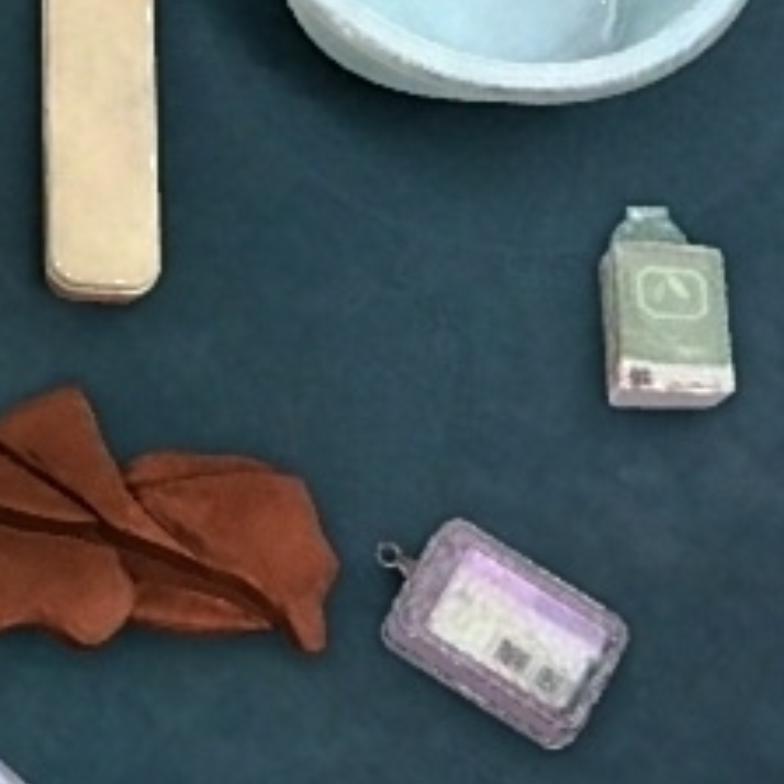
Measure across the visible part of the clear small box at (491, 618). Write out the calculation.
Physical span ≈ 6.3 cm
Opposite edges: (450, 685), (529, 560)
Span in the image = √((529 - 450)² + (685 - 560)²) = 148 px
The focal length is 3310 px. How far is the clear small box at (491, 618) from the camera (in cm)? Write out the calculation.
Distance = focal length · physical span / span in the image = 3310 · 6.3 / 148 = 140.9 cm
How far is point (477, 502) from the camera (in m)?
1.45
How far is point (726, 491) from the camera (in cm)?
146.2
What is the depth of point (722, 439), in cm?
147.4
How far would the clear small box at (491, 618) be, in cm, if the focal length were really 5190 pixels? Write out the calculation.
Distance = focal length · physical span / span in the image = 5190 · 6.3 / 148 = 220.9 cm
